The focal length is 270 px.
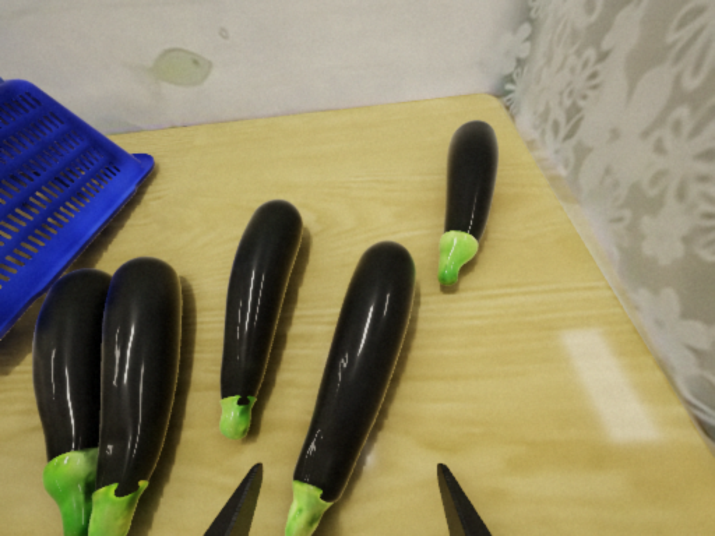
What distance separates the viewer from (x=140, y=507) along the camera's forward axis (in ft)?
0.467

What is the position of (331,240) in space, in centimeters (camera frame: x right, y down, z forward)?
(-2.2, -2.3, 22.8)

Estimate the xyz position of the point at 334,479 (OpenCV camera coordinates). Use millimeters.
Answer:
(-10, 94, 120)

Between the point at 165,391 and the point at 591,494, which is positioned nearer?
the point at 591,494

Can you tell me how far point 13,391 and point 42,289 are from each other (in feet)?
0.236

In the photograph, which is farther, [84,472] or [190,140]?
[190,140]

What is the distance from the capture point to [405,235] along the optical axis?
0.730ft

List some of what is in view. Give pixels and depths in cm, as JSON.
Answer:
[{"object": "dark purple eggplant", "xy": [352, 384], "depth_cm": 13.2}, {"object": "blue plastic basket", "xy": [21, 120], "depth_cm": 22.6}]

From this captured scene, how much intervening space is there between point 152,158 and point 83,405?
0.284 metres

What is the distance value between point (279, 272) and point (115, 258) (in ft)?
0.593

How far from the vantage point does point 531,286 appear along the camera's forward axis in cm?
18.5

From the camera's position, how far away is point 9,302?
0.204m

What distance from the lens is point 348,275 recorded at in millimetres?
207

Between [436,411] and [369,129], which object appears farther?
[369,129]

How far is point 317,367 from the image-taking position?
172mm

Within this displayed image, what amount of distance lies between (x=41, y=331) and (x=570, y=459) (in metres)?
0.302

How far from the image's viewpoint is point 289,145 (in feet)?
1.036

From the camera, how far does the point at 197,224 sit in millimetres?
259
